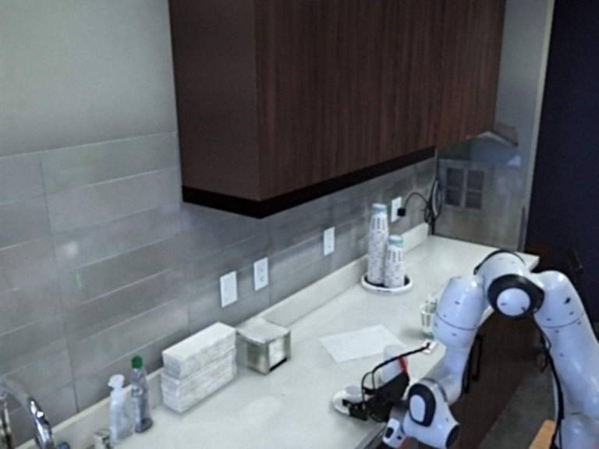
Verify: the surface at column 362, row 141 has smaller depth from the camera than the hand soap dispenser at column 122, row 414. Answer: No
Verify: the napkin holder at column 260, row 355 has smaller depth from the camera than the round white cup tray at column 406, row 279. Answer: Yes
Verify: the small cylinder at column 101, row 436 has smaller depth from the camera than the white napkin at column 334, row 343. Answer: Yes
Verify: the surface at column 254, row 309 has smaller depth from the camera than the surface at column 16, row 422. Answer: No
